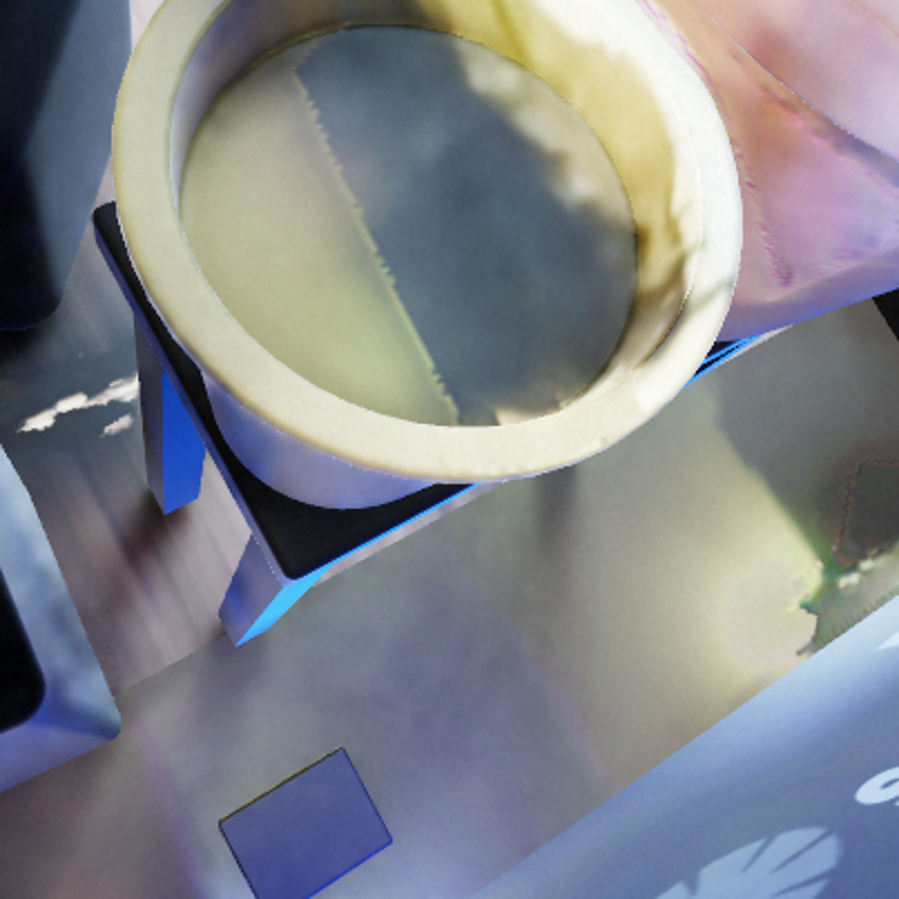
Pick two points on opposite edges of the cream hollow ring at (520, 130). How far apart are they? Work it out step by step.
True span ≈ 12.4 cm
Edge pixels: (120, 228), (742, 228)
Span in pixels = 742 - 120 = 622 px
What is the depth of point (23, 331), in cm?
72.5
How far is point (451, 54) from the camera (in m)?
0.251
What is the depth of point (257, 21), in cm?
22.4
